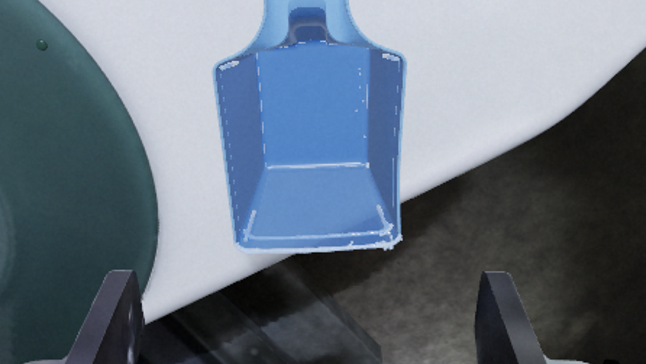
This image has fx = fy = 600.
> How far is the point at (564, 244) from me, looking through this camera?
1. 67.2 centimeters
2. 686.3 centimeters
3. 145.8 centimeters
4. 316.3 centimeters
3
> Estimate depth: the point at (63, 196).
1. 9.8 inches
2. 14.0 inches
1
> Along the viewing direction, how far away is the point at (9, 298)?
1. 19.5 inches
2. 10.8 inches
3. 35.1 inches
2
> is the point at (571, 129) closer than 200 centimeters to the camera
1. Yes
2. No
1
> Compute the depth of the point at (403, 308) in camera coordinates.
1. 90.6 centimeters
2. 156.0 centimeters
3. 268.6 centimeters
2
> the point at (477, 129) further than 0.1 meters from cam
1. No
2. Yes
2
